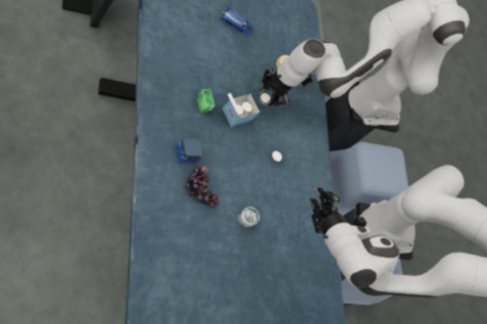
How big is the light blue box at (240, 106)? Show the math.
True size ≈ 10.9 cm
Endpoints: (225, 114), (253, 100)
Size in pixels = √((253 - 225)² + (114 - 100)²) = 31 px
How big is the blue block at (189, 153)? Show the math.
True size ≈ 7.6 cm
Endpoints: (189, 139), (189, 163)
Size in pixels = 163 - 139 = 24 px
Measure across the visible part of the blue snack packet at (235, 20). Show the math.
True size ≈ 11.9 cm
Endpoints: (222, 11), (249, 30)
Size in pixels = √((249 - 222)² + (30 - 11)²) = 33 px
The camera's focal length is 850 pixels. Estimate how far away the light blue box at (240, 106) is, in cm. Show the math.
Depth = focal length × true size / size in pixels = 850 × 10.9 / 31 = 298.9 cm
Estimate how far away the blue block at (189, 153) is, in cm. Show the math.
Depth = focal length × true size / size in pixels = 850 × 7.6 / 24 = 269.2 cm
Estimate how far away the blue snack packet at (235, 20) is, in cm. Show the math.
Depth = focal length × true size / size in pixels = 850 × 11.9 / 33 = 306.5 cm
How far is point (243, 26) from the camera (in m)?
3.081
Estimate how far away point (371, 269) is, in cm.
226.9
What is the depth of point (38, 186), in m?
3.263
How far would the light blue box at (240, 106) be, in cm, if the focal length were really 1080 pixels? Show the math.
Depth = focal length × true size / size in pixels = 1080 × 10.9 / 31 = 379.7 cm
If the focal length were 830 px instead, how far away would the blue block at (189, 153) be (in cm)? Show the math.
Depth = focal length × true size / size in pixels = 830 × 7.6 / 24 = 262.8 cm
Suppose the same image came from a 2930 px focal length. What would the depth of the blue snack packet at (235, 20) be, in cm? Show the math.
Depth = focal length × true size / size in pixels = 2930 × 11.9 / 33 = 1056.6 cm
